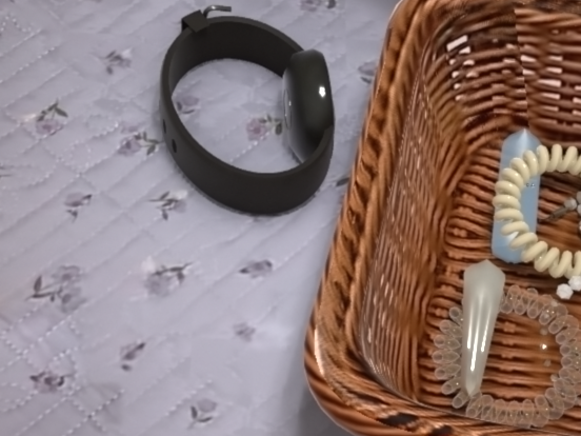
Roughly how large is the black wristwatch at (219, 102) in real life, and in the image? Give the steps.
True span ≈ 7.2 cm
Edges: (159, 73), (331, 156)
Span in the image = √((331 − 159)² + (156 − 73)²) = 191 px
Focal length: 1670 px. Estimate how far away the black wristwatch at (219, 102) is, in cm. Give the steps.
Depth = focal length × true span ÷ span in the image = 1670 × 7.2 ÷ 191 = 63.0 cm
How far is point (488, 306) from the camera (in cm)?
56.5
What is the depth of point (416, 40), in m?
0.597
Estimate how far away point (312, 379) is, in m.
0.512
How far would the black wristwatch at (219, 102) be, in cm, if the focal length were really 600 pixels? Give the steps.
Depth = focal length × true span ÷ span in the image = 600 × 7.2 ÷ 191 = 22.6 cm
